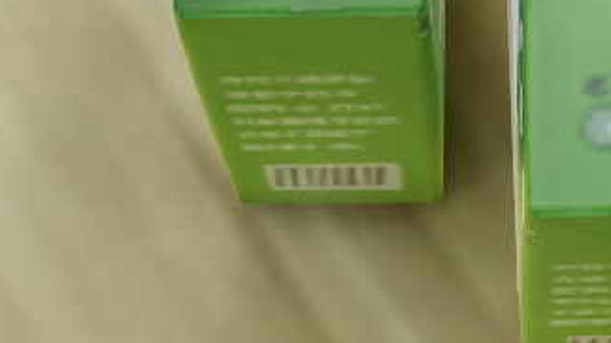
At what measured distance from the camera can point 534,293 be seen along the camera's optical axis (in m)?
0.433

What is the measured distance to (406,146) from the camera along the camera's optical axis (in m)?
0.464

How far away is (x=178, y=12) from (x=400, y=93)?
0.160 ft

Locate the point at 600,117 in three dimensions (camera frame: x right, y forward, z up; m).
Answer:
(0.044, 0.393, 0.008)

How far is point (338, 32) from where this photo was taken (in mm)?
409

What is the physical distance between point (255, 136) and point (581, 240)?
0.256 ft

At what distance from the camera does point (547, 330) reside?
45.7 cm

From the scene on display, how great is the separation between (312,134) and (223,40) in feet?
0.158

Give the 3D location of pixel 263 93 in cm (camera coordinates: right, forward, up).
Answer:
(-0.7, 43.8, 1.3)

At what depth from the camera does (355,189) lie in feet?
1.606

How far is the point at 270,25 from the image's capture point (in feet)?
1.335

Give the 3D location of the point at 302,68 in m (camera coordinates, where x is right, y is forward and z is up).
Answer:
(0.000, 0.427, 0.016)

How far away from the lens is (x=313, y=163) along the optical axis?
0.474 m

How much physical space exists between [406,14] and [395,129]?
56 millimetres

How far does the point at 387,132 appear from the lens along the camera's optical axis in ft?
1.499

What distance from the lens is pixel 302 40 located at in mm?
412
